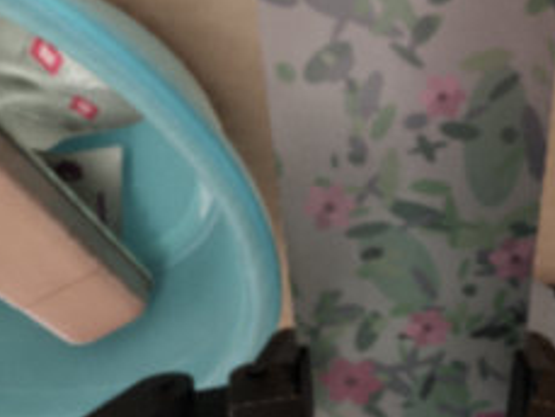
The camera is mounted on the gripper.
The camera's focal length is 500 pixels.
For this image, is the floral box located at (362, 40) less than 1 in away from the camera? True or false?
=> False.
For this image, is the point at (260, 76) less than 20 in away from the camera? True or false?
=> True.
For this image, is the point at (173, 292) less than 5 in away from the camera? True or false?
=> False.
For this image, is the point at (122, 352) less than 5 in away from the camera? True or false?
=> False.
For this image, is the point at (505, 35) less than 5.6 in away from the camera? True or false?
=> True.
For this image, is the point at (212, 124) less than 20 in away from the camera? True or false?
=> True.
